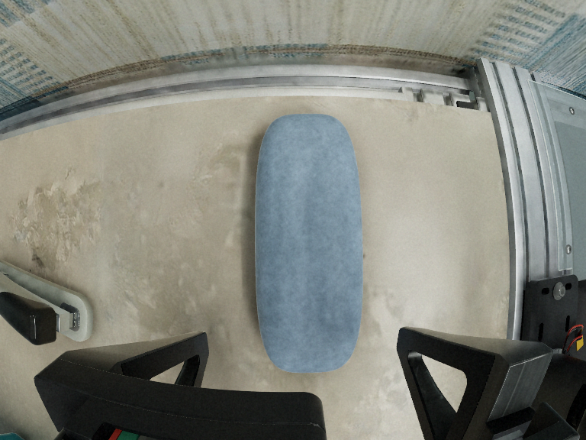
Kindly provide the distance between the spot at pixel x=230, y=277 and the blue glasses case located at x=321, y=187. 8.9 cm
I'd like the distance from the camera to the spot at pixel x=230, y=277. 19.7 cm
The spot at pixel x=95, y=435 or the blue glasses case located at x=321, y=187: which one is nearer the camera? the spot at pixel x=95, y=435
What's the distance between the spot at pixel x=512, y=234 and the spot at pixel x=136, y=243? 30.3 cm
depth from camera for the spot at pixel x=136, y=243 20.1 cm
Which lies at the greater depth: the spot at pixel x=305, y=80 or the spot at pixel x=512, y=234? the spot at pixel x=305, y=80
